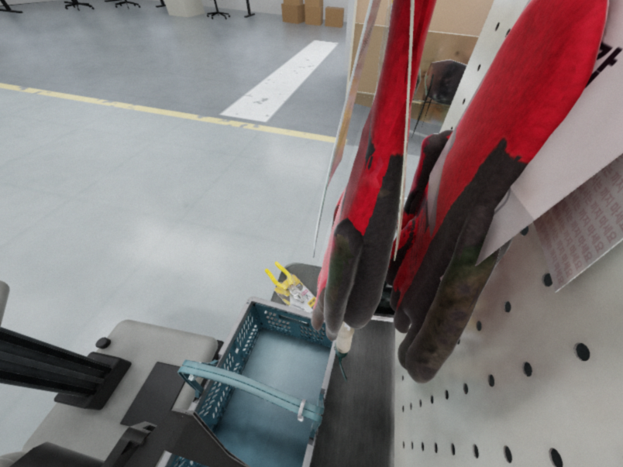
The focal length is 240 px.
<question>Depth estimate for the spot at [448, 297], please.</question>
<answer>0.082 m.</answer>
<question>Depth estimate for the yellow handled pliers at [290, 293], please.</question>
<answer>0.655 m.</answer>
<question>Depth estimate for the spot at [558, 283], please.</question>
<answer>0.072 m.</answer>
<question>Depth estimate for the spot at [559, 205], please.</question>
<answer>0.075 m.</answer>
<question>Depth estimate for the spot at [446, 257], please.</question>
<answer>0.087 m.</answer>
